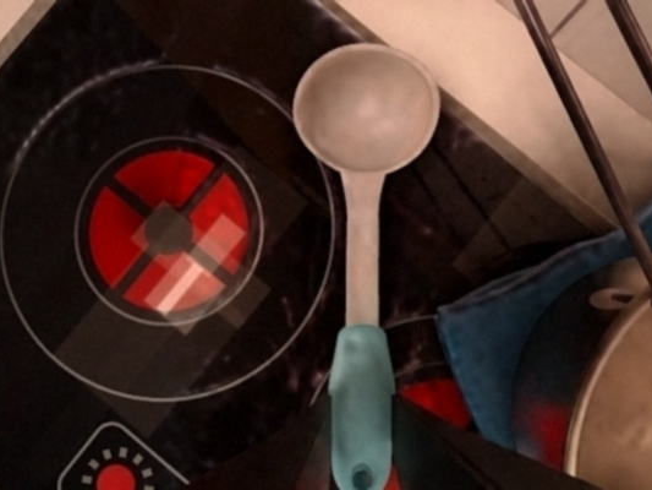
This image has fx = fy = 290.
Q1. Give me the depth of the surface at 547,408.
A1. 6.4cm.

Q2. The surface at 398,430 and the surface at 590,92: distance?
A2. 12.3cm.

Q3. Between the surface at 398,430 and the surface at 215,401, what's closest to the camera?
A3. The surface at 398,430.

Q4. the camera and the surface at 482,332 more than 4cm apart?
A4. Yep.

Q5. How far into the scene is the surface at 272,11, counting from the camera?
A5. 9.8cm.

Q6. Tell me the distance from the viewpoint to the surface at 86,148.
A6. 10.1cm.

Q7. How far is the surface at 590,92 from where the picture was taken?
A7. 9.3cm.

